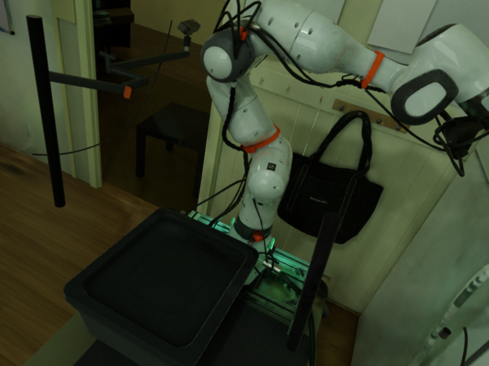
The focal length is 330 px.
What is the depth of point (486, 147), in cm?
115.8
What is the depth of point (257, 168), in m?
0.84
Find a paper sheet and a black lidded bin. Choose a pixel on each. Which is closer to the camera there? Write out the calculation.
Paper sheet: at (398, 28), depth: about 121.5 cm
Black lidded bin: at (166, 274), depth: about 84.1 cm
Comparison: 84.1 < 121.5
Closer: black lidded bin
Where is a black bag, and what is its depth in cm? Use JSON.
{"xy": [315, 178], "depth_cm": 159.3}
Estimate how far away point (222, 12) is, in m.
0.65
